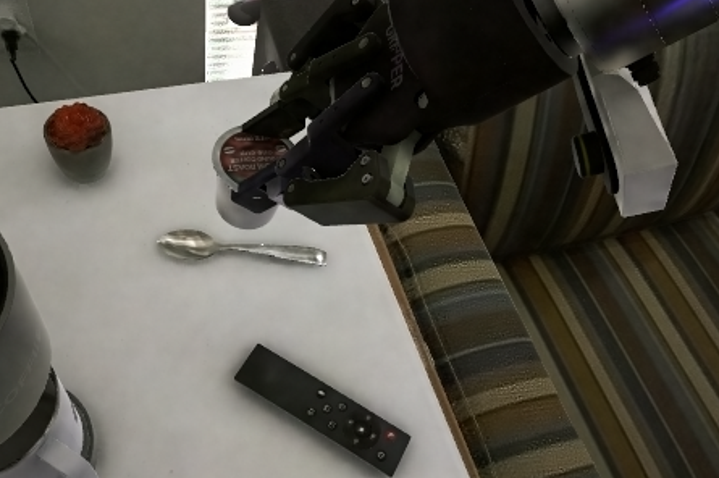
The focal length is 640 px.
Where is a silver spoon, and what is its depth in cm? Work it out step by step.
Position in the image: (196, 244)
Opposite edges: (158, 243), (324, 251)
Apparent size = sqrt((324 - 158)^2 + (251 - 243)^2) = 166 px
Real size ≈ 15.9 cm
Depth = focal length * real size / apparent size = 640 * 15.9 / 166 = 61.3 cm
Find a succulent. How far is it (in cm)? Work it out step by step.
Position in the image: (65, 131)
Opposite edges: (70, 105), (90, 182)
Apparent size = sqrt((90 - 70)^2 + (182 - 105)^2) = 80 px
Real size ≈ 7.7 cm
Depth = focal length * real size / apparent size = 640 * 7.7 / 80 = 61.6 cm
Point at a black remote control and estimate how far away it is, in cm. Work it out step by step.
Position in the image: (357, 430)
Opposite edges: (245, 360), (402, 458)
Apparent size = sqrt((402 - 245)^2 + (458 - 360)^2) = 185 px
Real size ≈ 15.1 cm
Depth = focal length * real size / apparent size = 640 * 15.1 / 185 = 52.2 cm
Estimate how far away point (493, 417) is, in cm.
62.0
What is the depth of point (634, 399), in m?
0.856
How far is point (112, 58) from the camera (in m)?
1.159
